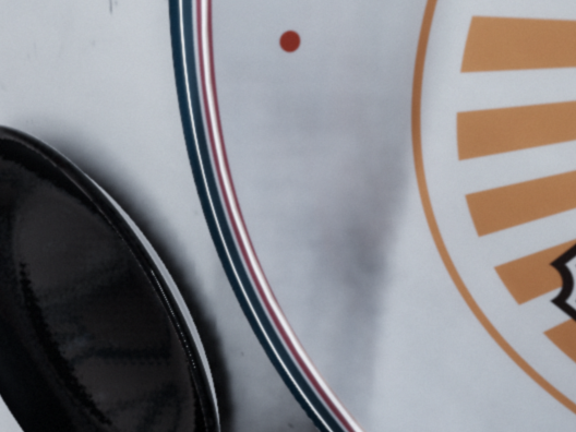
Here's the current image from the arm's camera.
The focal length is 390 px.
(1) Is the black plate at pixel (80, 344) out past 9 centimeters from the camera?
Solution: Yes
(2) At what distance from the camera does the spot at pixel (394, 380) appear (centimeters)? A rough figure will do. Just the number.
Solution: 7
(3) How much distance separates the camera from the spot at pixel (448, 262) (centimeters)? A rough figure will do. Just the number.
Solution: 7
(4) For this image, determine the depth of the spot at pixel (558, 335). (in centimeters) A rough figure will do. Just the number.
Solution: 6
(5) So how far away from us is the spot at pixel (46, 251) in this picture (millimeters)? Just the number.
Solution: 143
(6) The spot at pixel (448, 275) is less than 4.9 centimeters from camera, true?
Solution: No
